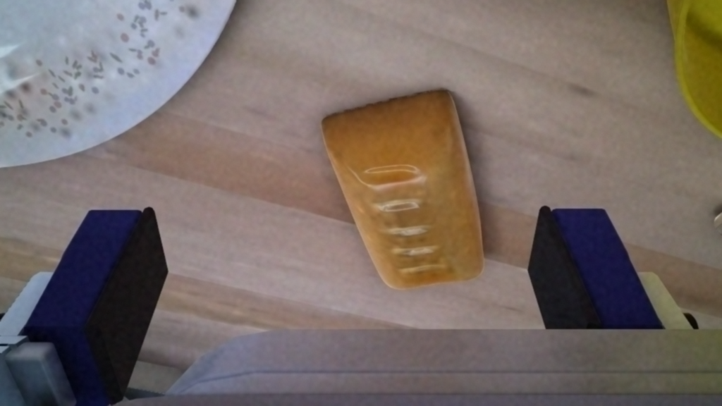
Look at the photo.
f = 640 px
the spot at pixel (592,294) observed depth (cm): 10.8
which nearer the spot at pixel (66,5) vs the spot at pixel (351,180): spot at pixel (66,5)
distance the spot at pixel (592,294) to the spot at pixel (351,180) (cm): 14.5
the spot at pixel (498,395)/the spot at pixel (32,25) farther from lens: spot at pixel (32,25)
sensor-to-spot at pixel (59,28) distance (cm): 21.0
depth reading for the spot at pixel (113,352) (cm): 11.0
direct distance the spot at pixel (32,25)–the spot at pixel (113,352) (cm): 14.8
